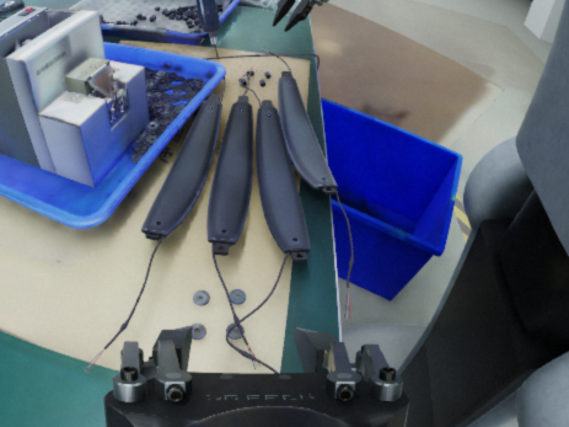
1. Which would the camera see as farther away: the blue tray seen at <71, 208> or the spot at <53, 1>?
It's the spot at <53, 1>.
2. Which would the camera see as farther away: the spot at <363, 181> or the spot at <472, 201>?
It's the spot at <363, 181>.
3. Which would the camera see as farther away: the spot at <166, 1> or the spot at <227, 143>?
It's the spot at <166, 1>.
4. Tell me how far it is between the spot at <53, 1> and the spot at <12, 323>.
Around 86.3cm.
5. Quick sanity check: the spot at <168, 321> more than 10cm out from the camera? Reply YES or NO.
YES.
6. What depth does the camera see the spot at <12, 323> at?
29.4cm, roughly.
